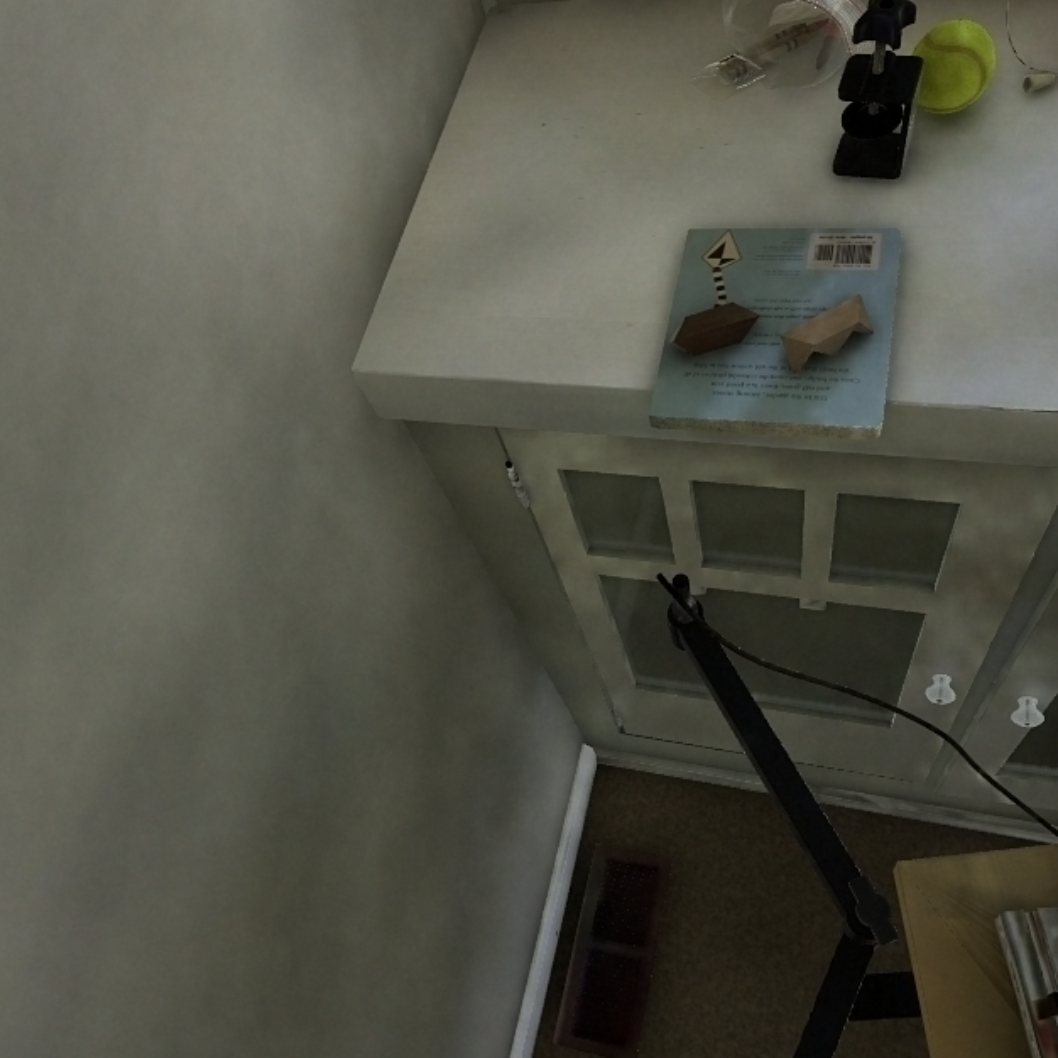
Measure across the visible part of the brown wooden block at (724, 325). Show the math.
Real span ≈ 6.6 cm
Opposite edges: (669, 342), (760, 315)
Span in pixels = sqrt((760 - 669)^2 + (342 - 315)^2) = 95 px
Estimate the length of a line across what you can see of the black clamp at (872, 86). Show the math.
Real span ≈ 5.7 cm
Opposite edges: (840, 81), (919, 94)
Span in pixels = sqrt((919 - 840)^2 + (94 - 81)^2) = 80 px
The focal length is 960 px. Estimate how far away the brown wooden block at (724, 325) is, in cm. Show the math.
Distance = focal length * real span / span in pixels = 960 * 6.6 / 95 = 66.7 cm
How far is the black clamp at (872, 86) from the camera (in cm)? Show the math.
Distance = focal length * real span / span in pixels = 960 * 5.7 / 80 = 68.4 cm
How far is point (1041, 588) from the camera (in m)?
0.89
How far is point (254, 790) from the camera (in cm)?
73.3
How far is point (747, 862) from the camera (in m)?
1.61
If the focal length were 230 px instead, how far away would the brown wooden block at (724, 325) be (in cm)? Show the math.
Distance = focal length * real span / span in pixels = 230 * 6.6 / 95 = 16.0 cm
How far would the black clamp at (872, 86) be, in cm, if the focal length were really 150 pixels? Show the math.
Distance = focal length * real span / span in pixels = 150 * 5.7 / 80 = 10.7 cm
